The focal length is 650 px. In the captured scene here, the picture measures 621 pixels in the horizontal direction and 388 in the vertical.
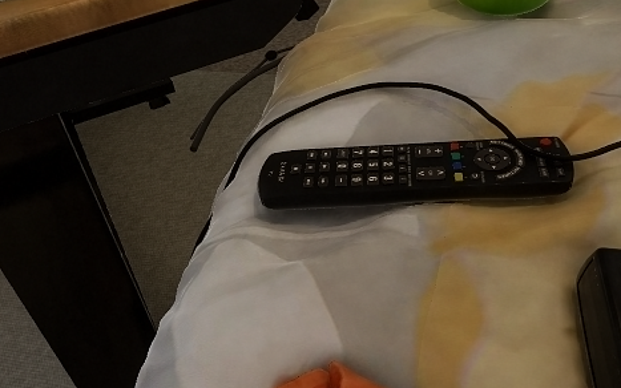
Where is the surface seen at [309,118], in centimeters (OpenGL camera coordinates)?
(-0.1, 6.0, -51.9)

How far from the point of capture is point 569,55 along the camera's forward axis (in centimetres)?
53.2

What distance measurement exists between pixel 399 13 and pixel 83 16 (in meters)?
0.29

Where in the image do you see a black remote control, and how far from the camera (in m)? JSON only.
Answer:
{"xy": [508, 177], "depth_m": 0.416}

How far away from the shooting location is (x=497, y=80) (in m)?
0.53

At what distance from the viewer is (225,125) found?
5.451 feet

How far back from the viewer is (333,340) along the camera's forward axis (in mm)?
355

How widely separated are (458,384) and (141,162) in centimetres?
135.9

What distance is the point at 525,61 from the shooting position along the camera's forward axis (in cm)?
54.1

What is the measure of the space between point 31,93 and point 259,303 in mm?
300

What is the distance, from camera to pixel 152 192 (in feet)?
4.95

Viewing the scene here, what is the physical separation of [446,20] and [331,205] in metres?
0.27

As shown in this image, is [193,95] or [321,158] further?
[193,95]

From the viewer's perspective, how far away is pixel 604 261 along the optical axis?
33.8 cm

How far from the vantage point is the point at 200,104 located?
5.720ft

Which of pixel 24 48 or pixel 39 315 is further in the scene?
pixel 39 315

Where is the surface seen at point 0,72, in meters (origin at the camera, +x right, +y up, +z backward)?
(-0.240, 0.095, -0.527)

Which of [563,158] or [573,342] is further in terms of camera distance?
[563,158]
